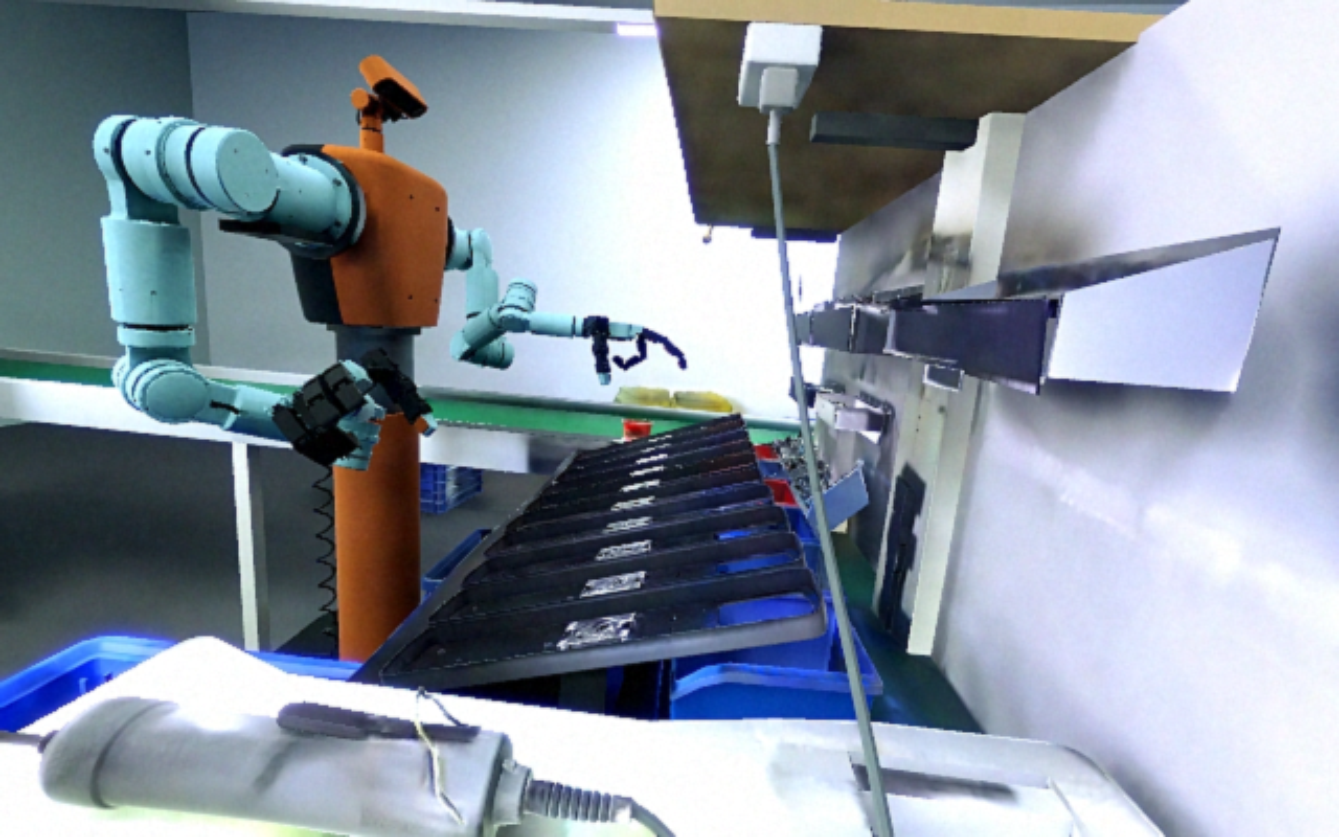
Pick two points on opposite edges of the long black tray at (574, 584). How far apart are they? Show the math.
True size ≈ 35.5 cm
Opposite edges: (437, 607), (802, 547)
Size in pixels = sqrt((802 - 437)^2 + (607 - 547)^2) = 370 px
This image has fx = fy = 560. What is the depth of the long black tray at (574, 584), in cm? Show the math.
Depth = focal length * true size / size in pixels = 560 * 35.5 / 370 = 53.7 cm
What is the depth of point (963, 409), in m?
0.53
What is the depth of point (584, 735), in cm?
30.7
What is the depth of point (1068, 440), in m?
0.39
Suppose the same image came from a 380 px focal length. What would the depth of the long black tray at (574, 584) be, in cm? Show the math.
Depth = focal length * true size / size in pixels = 380 * 35.5 / 370 = 36.5 cm
